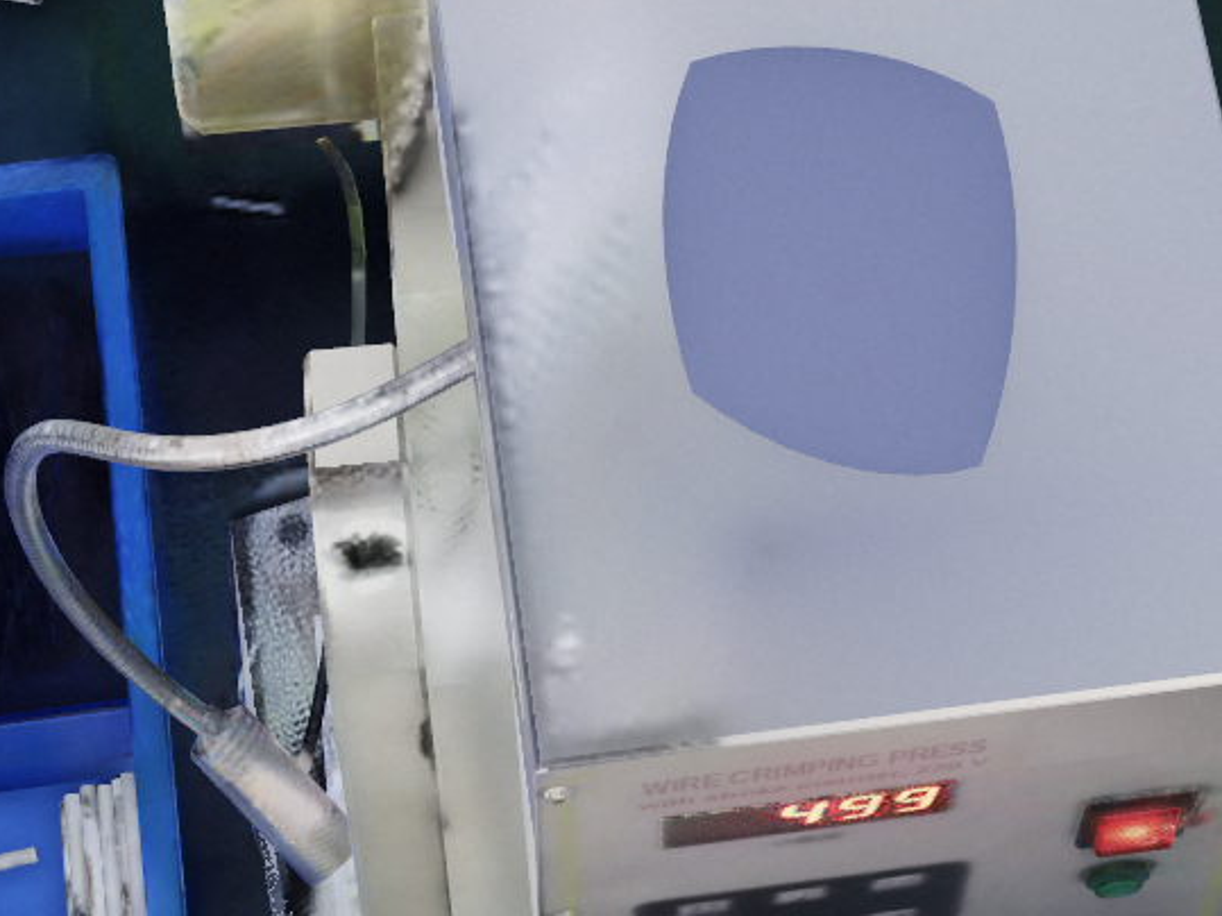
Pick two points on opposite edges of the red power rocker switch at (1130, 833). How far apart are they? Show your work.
Physical span ≈ 1.9 cm
Endpoints: (1095, 838), (1176, 827)
Span in the image = √((1176 - 1095)² + (838 - 827)²) = 82 px
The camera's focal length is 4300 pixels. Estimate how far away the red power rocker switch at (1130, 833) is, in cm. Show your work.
Distance from the camera = focal length · physical span / span in the image = 4300 · 1.9 / 82 = 99.6 cm
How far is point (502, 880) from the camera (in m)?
1.08
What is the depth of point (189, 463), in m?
1.03
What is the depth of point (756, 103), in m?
1.00
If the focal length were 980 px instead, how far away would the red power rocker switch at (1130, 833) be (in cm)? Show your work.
Distance from the camera = focal length · physical span / span in the image = 980 · 1.9 / 82 = 22.7 cm
